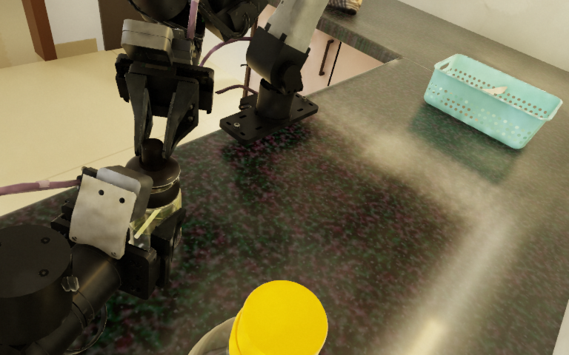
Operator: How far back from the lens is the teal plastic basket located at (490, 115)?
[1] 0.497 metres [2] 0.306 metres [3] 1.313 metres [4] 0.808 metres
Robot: 4
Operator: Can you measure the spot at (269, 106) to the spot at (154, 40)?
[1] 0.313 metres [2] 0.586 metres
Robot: 1
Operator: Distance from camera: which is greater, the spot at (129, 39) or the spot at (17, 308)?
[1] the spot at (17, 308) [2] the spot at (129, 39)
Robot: 2
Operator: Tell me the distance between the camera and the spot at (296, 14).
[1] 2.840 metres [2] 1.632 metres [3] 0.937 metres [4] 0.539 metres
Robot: 4
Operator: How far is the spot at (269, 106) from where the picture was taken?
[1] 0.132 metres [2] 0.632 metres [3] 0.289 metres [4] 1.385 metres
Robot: 2
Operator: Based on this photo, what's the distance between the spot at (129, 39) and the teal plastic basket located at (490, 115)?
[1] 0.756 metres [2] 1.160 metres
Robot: 1
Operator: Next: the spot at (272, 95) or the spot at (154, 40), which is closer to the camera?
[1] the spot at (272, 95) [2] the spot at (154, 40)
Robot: 2
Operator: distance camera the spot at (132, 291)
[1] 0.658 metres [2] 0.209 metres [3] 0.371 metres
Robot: 3
